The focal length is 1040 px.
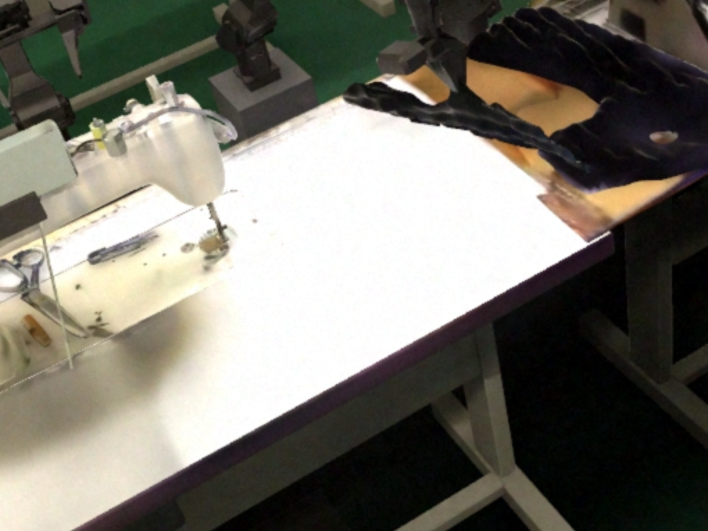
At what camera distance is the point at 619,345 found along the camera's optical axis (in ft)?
6.864

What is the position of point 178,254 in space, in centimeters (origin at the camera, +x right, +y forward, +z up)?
(-24.9, 148.3, 1.6)

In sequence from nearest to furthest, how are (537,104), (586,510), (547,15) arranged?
(537,104) < (547,15) < (586,510)

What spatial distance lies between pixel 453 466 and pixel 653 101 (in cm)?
86.3

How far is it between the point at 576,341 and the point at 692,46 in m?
0.823

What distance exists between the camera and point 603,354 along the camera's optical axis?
214.1cm

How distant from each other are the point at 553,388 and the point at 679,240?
1.538 feet

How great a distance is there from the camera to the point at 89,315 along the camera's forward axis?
4.674 ft

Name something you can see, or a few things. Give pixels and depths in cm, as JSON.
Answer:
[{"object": "brown sheet", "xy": [585, 208], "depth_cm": 138.0}, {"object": "scissors", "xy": [47, 305], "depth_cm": 144.3}, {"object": "black garment", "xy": [449, 114], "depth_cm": 149.3}]

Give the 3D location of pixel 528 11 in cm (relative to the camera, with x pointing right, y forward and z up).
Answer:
(28.7, 169.8, 41.8)

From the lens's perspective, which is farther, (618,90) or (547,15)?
(547,15)

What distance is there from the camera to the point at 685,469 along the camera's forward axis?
6.282 feet

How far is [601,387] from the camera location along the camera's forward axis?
82.22 inches

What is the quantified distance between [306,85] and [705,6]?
65.9 centimetres

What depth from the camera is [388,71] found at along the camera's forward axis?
1.338 metres

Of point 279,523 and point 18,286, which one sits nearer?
point 18,286

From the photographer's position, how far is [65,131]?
5.458 feet

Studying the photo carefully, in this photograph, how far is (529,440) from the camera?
2.031 metres
